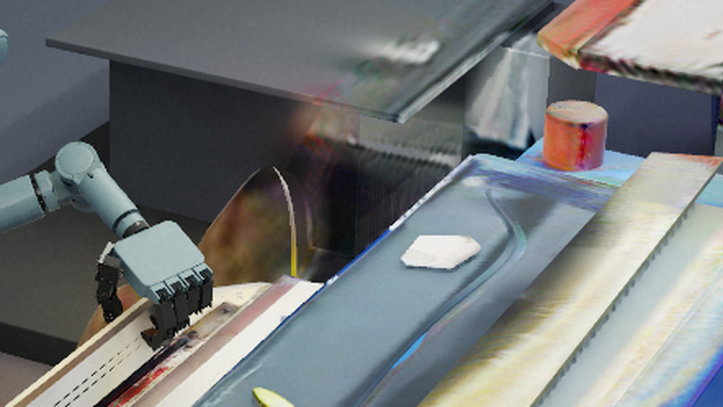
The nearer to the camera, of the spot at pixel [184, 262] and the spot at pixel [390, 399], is the spot at pixel [390, 399].
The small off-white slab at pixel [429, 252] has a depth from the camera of 3.06 metres.
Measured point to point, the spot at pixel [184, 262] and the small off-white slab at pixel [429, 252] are 0.47 metres apart.
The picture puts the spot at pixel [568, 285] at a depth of 2.98 metres.
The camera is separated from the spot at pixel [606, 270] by 3.02 metres.
